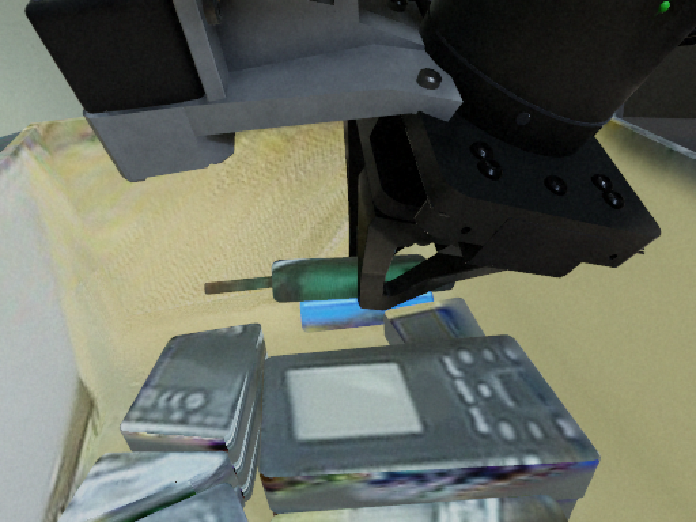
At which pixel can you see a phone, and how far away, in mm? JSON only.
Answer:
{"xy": [125, 480], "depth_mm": 128}

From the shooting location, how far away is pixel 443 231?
0.097 metres

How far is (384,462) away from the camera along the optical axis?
0.406 feet

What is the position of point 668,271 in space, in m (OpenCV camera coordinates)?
(0.098, 0.003, 0.136)

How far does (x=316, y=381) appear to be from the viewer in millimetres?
149

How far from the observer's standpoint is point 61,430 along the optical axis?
14.8 cm

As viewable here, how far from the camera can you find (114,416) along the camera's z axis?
0.603ft

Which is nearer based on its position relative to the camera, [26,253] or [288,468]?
[288,468]

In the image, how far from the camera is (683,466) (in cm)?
14.4

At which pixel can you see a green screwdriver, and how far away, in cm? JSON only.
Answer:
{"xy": [311, 283], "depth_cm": 18.4}

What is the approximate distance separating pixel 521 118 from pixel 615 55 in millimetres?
21

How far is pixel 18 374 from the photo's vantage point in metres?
0.130

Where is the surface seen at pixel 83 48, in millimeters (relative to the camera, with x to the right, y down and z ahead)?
(-56, -45, 93)

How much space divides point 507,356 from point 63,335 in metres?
0.159

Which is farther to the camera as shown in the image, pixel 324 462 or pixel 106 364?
pixel 106 364

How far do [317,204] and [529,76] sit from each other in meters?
0.137

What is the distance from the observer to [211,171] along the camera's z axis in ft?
0.658

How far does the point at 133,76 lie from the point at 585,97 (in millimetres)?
102

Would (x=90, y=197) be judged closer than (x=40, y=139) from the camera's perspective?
No
